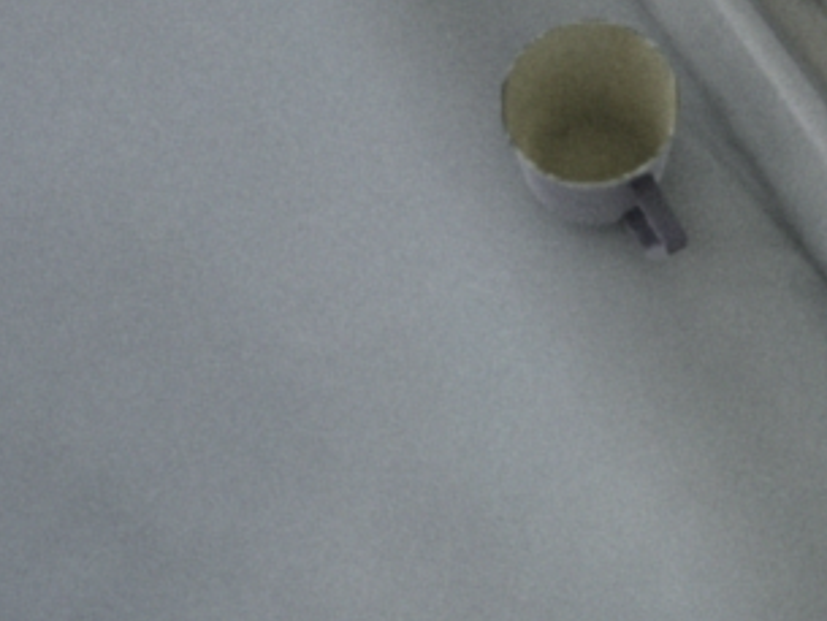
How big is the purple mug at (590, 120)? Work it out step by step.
Real span ≈ 11.0 cm
Edges: (585, 19), (596, 221)
Span in pixels = √((596 − 585)² + (221 − 19)²) = 202 px
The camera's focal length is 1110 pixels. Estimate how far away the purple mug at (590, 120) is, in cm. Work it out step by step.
Distance from the camera = focal length × real span / span in pixels = 1110 × 11.0 / 202 = 60.4 cm
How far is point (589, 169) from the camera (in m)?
0.651
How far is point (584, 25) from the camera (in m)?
0.574
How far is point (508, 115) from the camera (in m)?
0.570
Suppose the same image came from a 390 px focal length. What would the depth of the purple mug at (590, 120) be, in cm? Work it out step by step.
Distance from the camera = focal length × real span / span in pixels = 390 × 11.0 / 202 = 21.2 cm
